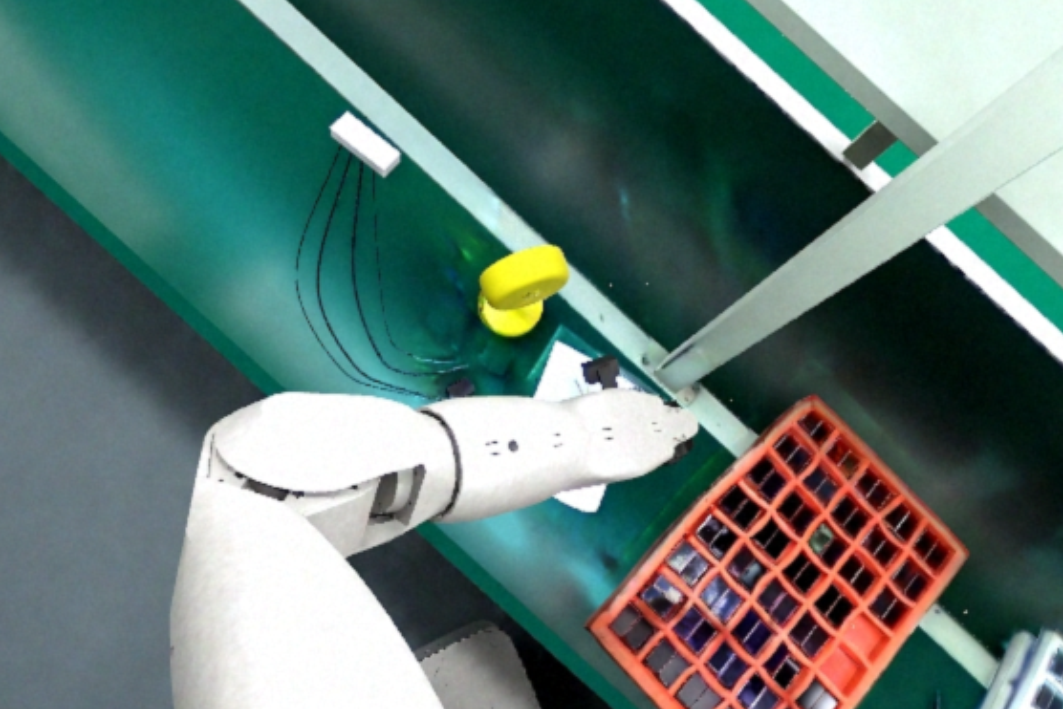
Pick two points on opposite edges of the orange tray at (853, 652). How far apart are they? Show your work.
Real size ≈ 36.0 cm
Edges: (688, 508), (871, 687)
Size in pixels = √((871 − 688)² + (687 − 508)²) = 256 px
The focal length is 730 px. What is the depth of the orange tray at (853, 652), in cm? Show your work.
Depth = focal length × real size ÷ size in pixels = 730 × 36.0 ÷ 256 = 102.7 cm
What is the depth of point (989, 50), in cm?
60.3
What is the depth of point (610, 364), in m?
0.93
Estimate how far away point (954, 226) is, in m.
1.30
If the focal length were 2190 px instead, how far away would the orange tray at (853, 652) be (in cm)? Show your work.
Depth = focal length × real size ÷ size in pixels = 2190 × 36.0 ÷ 256 = 308.0 cm
